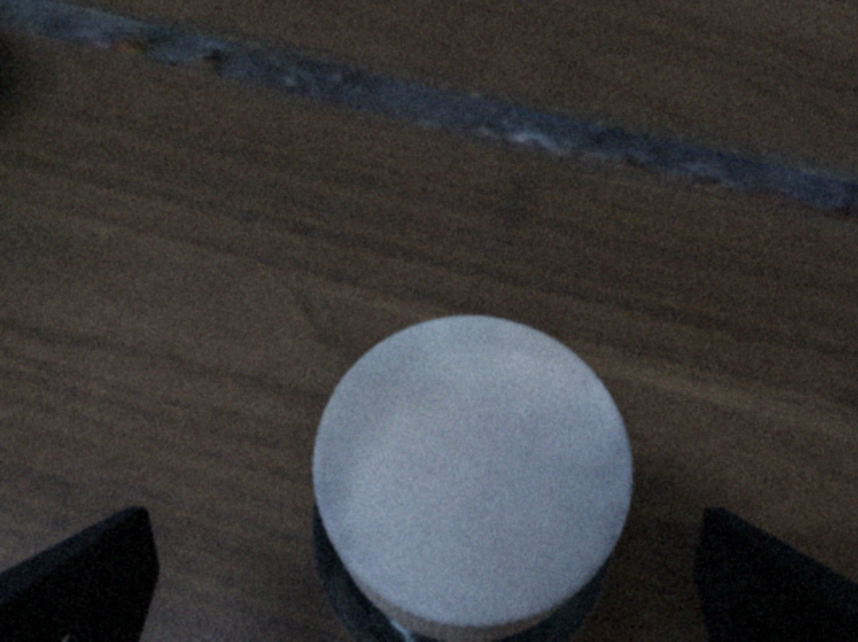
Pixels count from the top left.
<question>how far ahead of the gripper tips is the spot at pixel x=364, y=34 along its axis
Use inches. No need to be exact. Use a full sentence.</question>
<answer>Along where the gripper points, the separation between its tips and the spot at pixel x=364, y=34 is 7 in.</answer>
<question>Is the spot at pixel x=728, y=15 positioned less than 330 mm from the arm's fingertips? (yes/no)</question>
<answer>yes</answer>
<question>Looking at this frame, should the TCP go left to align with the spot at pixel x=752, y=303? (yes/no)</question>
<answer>no</answer>
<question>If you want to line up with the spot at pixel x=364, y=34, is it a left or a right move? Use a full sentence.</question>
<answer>To line up with the spot at pixel x=364, y=34, the gripper must shift left.</answer>
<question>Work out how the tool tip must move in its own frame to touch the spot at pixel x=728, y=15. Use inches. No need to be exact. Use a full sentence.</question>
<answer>In the end effector's own frame, reaching the spot at pixel x=728, y=15 takes a move of 4 in to the right, 3 in up and 7 in forward.</answer>
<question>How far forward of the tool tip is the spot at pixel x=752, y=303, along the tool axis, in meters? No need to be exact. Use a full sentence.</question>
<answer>The spot at pixel x=752, y=303 lies ahead of the gripper tips, along the gripper axis, by 0.08 m.</answer>
